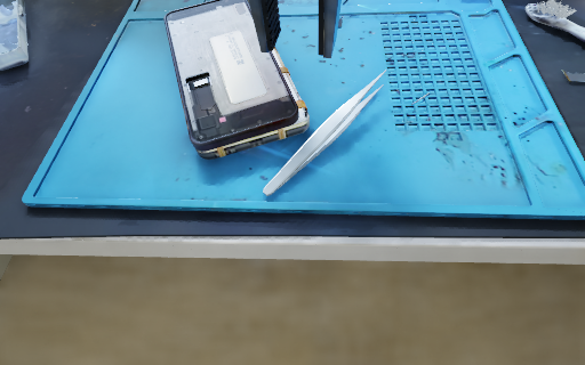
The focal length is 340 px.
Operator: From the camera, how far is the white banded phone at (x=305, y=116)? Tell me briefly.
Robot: 22 cm from the camera.
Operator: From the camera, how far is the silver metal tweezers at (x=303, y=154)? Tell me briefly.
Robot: 21 cm from the camera.
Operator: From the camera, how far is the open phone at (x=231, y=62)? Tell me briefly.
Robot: 24 cm from the camera.
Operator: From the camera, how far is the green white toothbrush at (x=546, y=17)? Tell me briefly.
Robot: 27 cm from the camera.
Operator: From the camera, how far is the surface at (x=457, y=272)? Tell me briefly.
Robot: 93 cm from the camera.
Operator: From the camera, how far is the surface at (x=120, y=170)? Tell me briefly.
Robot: 22 cm from the camera.
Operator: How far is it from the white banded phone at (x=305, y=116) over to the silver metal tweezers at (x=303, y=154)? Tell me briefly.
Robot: Estimated: 3 cm.
